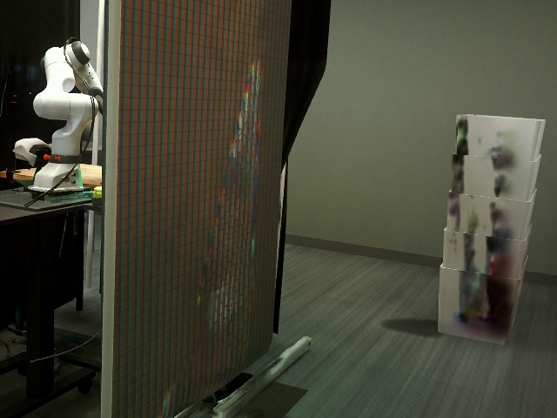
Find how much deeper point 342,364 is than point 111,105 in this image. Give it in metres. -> 1.66
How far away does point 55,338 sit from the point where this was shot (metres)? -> 3.49
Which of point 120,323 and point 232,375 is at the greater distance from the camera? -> point 232,375
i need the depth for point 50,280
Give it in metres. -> 2.57
